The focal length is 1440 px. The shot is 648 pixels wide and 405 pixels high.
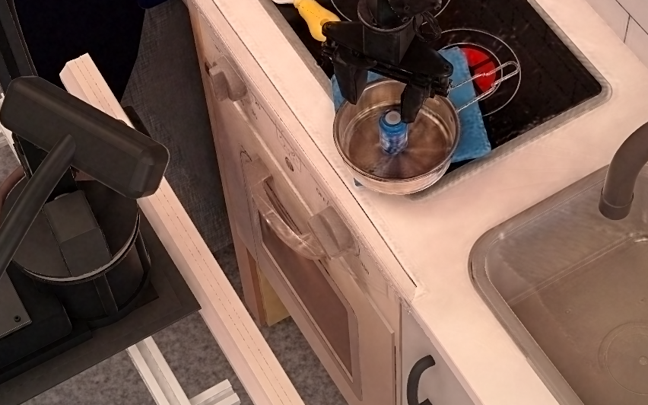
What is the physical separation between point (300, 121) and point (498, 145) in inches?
6.28

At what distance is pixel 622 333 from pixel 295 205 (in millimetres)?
321

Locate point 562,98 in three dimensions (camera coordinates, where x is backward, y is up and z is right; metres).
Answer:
(-1.151, 0.083, 0.191)

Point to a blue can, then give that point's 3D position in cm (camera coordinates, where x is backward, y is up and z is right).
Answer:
(395, 143), at (-110.7, 4.5, 5.5)

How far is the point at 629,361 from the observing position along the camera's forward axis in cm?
110.0

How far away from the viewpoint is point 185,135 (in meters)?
1.610

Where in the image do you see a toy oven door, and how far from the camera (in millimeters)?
(366, 342), 1278 millimeters

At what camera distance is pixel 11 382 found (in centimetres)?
103.6

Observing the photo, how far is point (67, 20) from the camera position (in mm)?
1362

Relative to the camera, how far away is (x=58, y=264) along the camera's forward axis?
989 millimetres

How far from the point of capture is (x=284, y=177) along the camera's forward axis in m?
1.267

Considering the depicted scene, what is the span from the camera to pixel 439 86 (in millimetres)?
1033

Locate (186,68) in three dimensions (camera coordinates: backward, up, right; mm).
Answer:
(-1522, 141, -145)

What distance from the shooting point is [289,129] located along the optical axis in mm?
1154

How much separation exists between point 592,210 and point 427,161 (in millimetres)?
135

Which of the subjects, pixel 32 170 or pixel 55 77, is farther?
pixel 55 77

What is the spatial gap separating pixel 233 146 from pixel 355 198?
1.023 feet

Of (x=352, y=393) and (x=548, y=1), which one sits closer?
(x=548, y=1)

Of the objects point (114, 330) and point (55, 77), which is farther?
point (55, 77)
